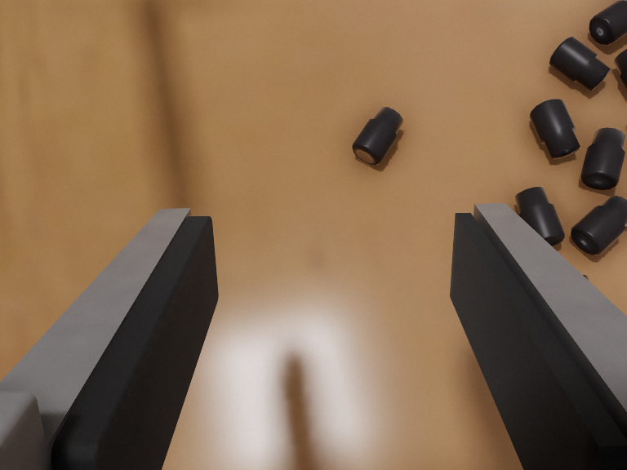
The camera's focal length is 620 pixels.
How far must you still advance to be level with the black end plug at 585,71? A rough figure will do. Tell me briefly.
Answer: 8 centimeters forward.
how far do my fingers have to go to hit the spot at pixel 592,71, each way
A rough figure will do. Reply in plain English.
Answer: To get to the spot at pixel 592,71: 6 centimeters to the right, 2 centimeters up and 7 centimeters forward.
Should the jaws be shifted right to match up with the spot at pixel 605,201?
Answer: Yes
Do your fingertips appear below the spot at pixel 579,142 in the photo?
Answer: Yes.
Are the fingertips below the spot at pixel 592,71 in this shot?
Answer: Yes.
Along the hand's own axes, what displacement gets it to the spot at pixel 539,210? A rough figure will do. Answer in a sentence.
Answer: You'd move 5 centimeters to the right, 1 centimeter down and 5 centimeters forward.
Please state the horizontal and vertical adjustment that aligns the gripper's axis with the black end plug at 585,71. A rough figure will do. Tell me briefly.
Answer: Go 6 centimeters to the right and 2 centimeters up.
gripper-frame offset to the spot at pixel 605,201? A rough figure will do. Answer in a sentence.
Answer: The gripper should go 6 centimeters to the right, 1 centimeter down and 5 centimeters forward.
